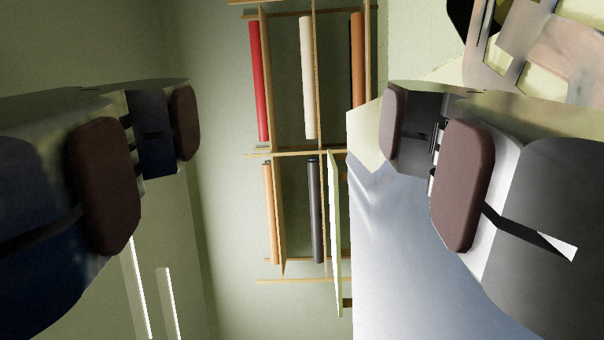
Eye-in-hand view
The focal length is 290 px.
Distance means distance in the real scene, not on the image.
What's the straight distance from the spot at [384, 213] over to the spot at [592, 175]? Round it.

Approximately 43 cm.

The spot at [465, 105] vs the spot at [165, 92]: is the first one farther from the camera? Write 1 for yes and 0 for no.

0

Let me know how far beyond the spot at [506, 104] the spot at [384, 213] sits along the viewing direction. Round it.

The spot at [384, 213] is 39 cm farther back.

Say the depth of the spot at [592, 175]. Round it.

That's 4 cm.

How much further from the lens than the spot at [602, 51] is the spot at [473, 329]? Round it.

The spot at [473, 329] is farther by 10 cm.

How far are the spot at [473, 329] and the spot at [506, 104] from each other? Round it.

About 20 cm, straight-line.

